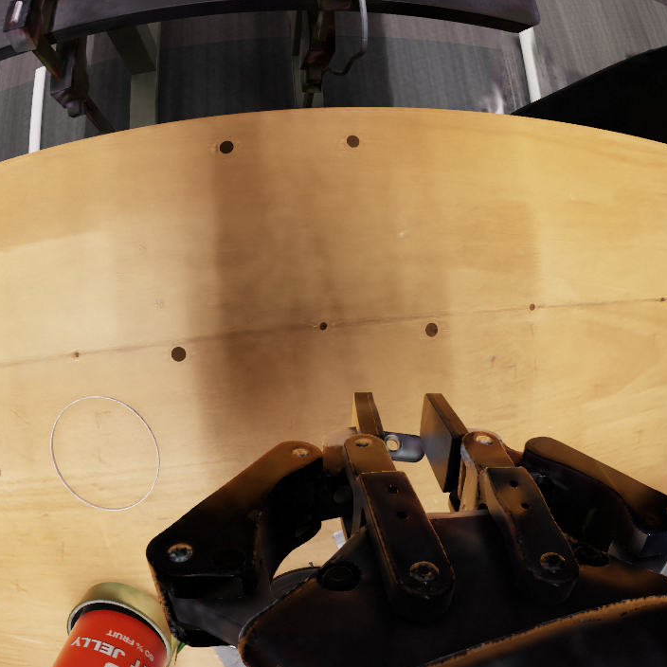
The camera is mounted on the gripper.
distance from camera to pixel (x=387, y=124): 270 mm
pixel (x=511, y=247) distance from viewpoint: 286 mm
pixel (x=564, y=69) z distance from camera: 1204 mm
